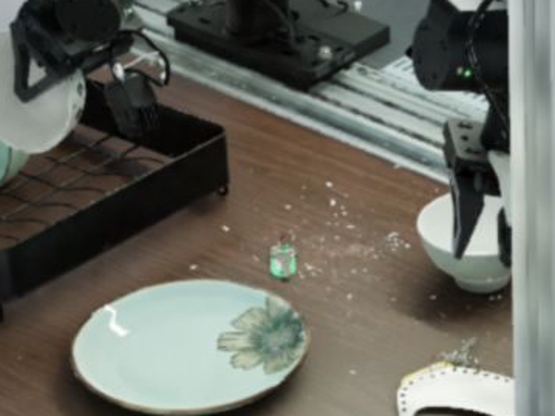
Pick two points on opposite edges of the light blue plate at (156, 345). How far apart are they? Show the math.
Physical span ≈ 20.0 cm
Edges: (69, 347), (308, 347)
Span in pixels = 308 - 69 = 239 px
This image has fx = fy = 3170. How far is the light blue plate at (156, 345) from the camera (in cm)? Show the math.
Depth = focal length × physical span / span in pixels = 3170 × 20.0 / 239 = 265.3 cm
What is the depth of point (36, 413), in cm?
260.5
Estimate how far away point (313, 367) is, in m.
2.65
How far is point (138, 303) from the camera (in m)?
2.71
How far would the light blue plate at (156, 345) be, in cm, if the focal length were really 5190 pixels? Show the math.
Depth = focal length × physical span / span in pixels = 5190 × 20.0 / 239 = 434.3 cm
